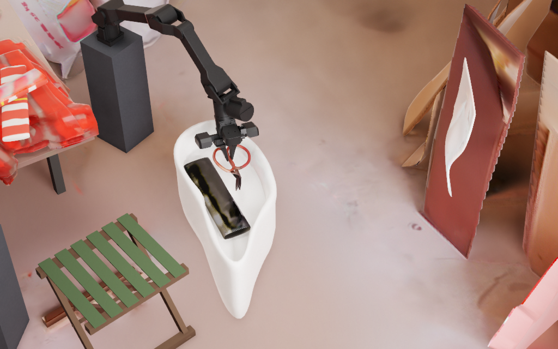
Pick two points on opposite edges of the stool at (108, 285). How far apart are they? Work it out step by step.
Actual size: about 35.3 cm
Edges: (53, 291), (183, 277)
Size in the image = sqrt((183 - 53)^2 + (291 - 277)^2) = 131 px
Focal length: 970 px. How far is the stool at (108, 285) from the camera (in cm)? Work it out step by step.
Depth = focal length * actual size / size in the image = 970 * 35.3 / 131 = 261.4 cm
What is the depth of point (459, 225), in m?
2.963
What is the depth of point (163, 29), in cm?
280.1
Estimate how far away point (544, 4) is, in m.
3.091
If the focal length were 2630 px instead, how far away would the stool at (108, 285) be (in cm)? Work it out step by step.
Depth = focal length * actual size / size in the image = 2630 * 35.3 / 131 = 708.7 cm
